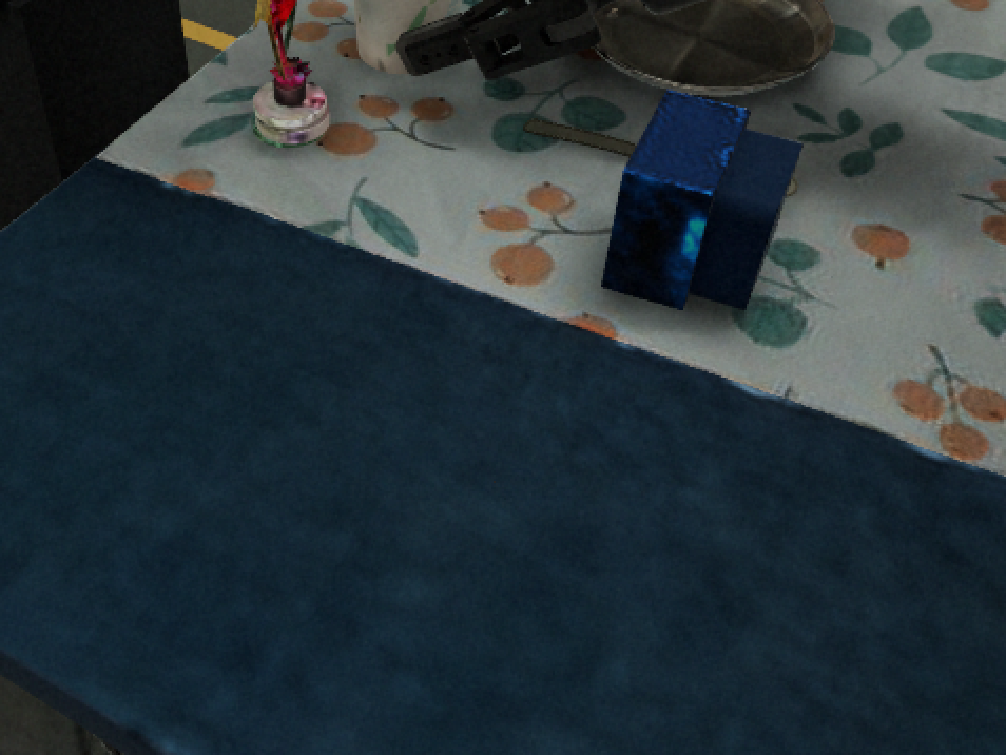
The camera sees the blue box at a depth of 18.7 inches.
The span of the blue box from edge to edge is 2.4 inches.
